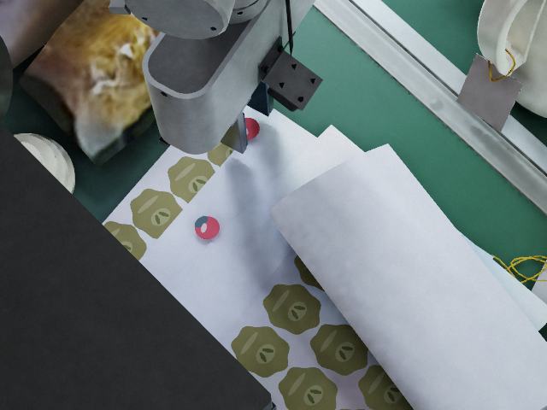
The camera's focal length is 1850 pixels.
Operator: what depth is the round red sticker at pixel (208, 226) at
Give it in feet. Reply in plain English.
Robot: The camera is 4.3ft from the round red sticker at pixel (208, 226).
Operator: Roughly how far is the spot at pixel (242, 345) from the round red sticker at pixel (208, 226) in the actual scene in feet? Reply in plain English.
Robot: Roughly 0.3ft in a straight line.
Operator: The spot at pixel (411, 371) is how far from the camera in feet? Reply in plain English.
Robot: Somewhere near 4.1ft.
